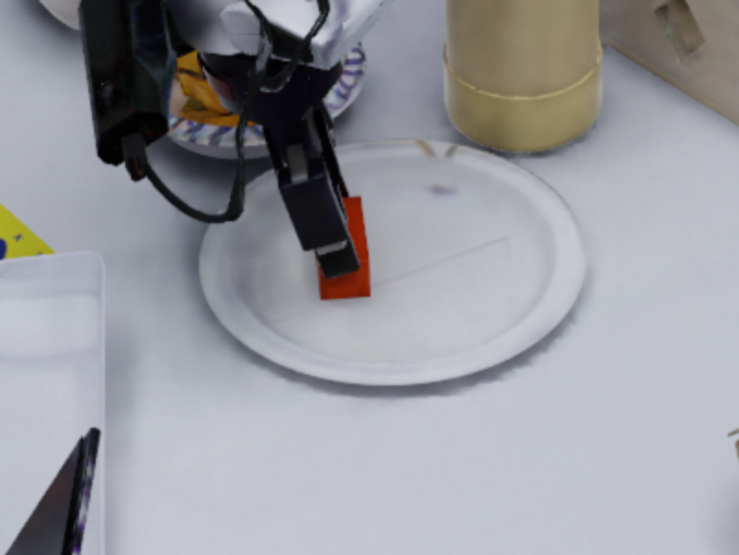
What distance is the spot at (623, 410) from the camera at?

3.14 m

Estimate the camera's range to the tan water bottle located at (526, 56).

3.27 m

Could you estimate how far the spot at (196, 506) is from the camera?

3.09 m

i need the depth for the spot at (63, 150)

3.34 m

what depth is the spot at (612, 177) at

3.30 m

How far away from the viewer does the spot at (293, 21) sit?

3.04 m

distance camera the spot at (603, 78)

3.37 m

